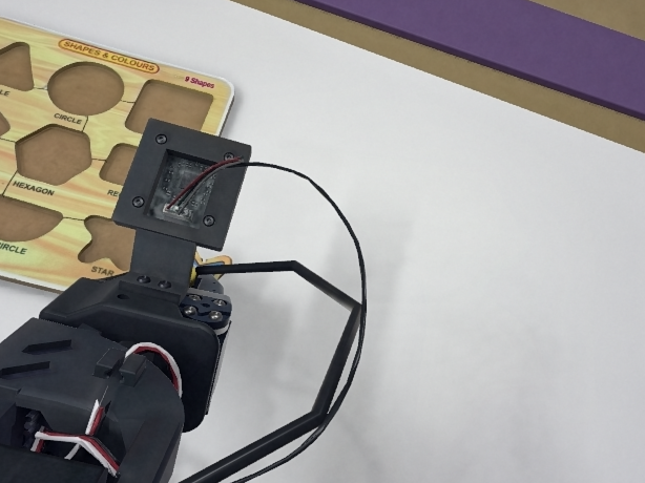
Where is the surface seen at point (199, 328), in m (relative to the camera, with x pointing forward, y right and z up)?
(0.187, -0.044, -0.031)

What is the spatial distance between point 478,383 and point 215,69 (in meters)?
0.290

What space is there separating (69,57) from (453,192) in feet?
0.952

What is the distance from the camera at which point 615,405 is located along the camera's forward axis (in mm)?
333

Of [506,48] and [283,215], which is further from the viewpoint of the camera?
[506,48]

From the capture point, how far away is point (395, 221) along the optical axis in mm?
367

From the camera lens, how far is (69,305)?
19.3 cm

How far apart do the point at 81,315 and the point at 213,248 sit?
2.04 inches

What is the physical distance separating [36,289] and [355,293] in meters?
0.187

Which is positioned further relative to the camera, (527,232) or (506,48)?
(506,48)

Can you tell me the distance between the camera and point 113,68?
1.228 ft

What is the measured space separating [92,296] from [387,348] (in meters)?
0.182

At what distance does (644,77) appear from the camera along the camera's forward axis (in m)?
0.516

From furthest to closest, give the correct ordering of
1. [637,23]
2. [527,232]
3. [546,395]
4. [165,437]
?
[637,23] → [527,232] → [546,395] → [165,437]

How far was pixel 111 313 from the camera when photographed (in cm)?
18.5

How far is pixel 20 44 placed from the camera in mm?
372

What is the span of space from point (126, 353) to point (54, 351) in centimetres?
2.5

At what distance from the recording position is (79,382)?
15.6cm

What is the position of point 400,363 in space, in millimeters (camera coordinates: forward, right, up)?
(319, 47, -74)

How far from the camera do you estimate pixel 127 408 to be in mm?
154

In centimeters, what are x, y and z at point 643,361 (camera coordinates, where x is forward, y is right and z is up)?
(35.2, 21.3, -8.0)

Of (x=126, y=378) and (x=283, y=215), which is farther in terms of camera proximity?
(x=283, y=215)

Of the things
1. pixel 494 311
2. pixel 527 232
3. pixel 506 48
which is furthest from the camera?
pixel 506 48
